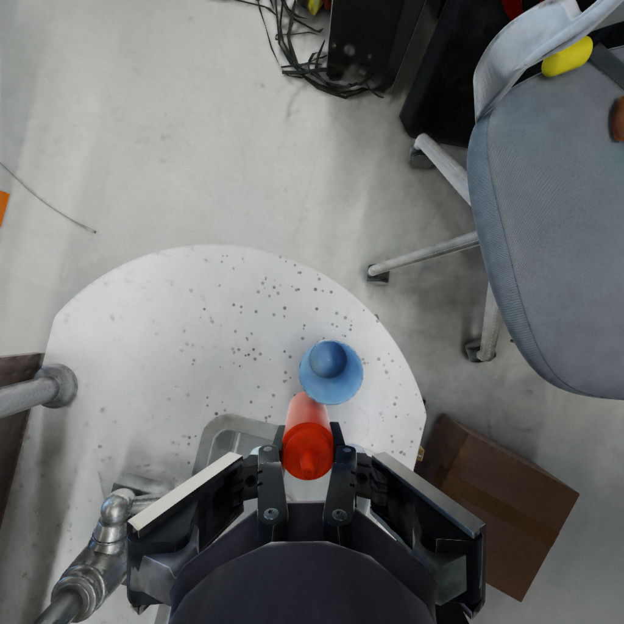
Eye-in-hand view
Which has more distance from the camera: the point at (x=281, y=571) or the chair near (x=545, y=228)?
The chair near (x=545, y=228).
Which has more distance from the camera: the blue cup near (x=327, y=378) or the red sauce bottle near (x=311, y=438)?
The blue cup.
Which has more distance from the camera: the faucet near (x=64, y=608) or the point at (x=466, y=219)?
The point at (x=466, y=219).
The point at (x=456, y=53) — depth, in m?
Approx. 0.581 m.
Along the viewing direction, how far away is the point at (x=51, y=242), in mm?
Approx. 856 mm.
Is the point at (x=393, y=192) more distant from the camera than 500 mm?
Yep.
